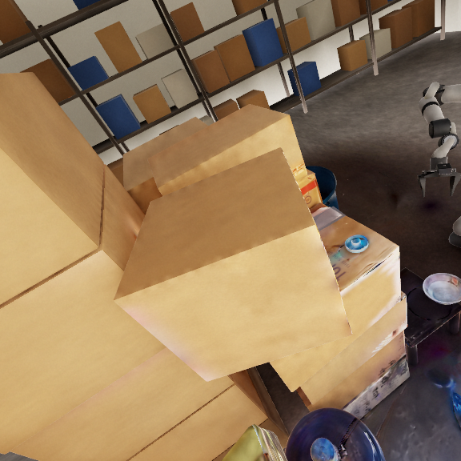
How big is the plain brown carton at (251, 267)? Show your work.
Actual span ~ 32.7 cm
Endpoints: (132, 317), (320, 239)
Span in the image = sqrt((320 - 132)**2 + (317 - 239)**2) = 204 px
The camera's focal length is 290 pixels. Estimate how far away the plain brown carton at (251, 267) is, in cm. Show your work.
Distance from the camera = focal length * actual span / span in the image = 290 * 32.7 / 204 = 46.5 cm
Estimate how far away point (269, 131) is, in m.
0.792
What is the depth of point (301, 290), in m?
0.478
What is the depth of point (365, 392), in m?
1.041
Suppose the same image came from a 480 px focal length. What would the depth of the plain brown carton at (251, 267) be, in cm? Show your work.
Distance from the camera = focal length * actual span / span in the image = 480 * 32.7 / 204 = 76.9 cm
